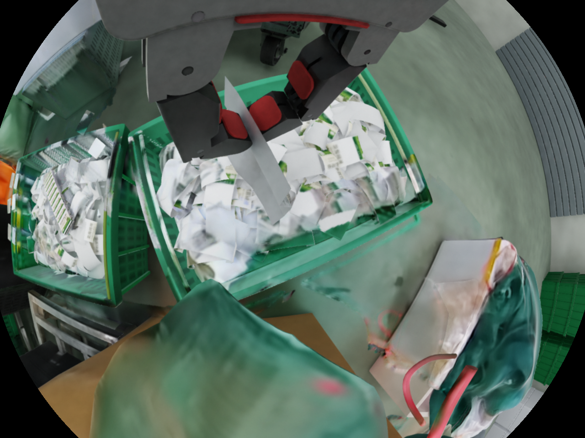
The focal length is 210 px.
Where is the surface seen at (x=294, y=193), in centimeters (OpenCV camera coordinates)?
(0.3, -4.8, 38.7)

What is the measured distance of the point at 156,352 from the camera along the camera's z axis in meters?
0.14

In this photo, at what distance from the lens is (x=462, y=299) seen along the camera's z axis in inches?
17.01

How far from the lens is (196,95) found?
9.5 centimetres

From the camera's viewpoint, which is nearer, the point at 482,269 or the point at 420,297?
the point at 482,269

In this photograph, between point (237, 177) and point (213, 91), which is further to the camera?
point (237, 177)

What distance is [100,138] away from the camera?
33.0cm

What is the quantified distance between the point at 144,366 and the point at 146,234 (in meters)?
0.49

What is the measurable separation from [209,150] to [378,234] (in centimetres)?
33.3

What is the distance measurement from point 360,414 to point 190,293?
172 mm

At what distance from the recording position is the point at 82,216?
0.33 meters

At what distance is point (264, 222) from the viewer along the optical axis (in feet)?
1.20

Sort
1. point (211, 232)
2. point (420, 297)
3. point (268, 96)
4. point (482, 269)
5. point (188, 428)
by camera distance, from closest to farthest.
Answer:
point (188, 428)
point (268, 96)
point (211, 232)
point (482, 269)
point (420, 297)

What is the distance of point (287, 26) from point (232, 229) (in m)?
0.52

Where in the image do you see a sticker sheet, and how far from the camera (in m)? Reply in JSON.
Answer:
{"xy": [274, 203], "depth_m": 0.318}

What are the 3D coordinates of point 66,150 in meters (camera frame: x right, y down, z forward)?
(-0.623, -0.189, 0.318)

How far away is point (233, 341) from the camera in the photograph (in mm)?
124

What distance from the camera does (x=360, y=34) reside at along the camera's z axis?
0.09 meters
